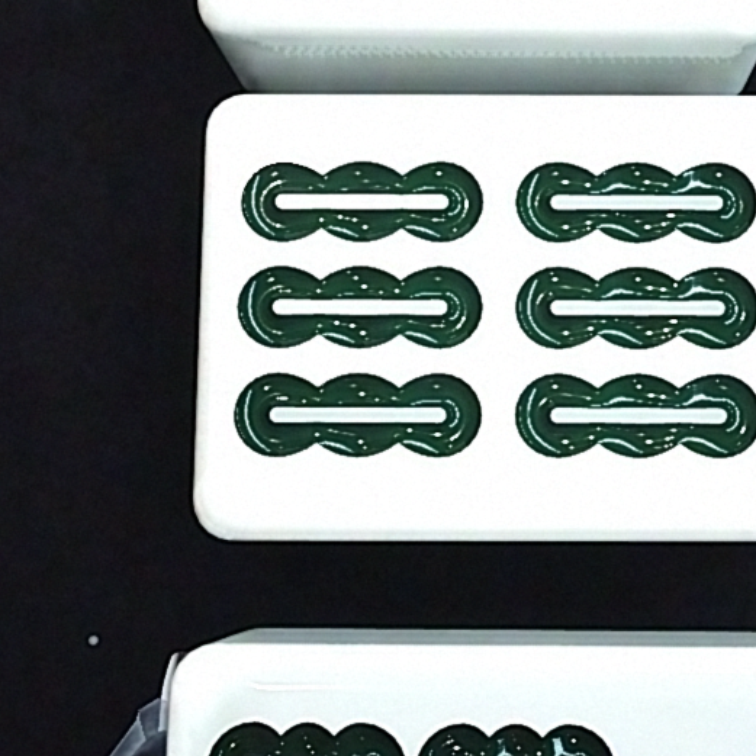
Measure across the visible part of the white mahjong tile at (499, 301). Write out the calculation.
Physical span ≈ 3.2 cm
Edge pixels: (499, 96), (499, 540)
Apparent span = 540 − 96 = 444 px
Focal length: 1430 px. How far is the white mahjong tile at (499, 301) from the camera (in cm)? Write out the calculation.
Distance = focal length × physical span ÷ apparent span = 1430 × 3.2 ÷ 444 = 10.3 cm
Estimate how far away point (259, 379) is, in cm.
10.2
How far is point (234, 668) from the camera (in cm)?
9.0
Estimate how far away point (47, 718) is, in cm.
12.0
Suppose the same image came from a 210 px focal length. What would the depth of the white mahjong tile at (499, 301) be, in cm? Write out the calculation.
Distance = focal length × physical span ÷ apparent span = 210 × 3.2 ÷ 444 = 1.5 cm
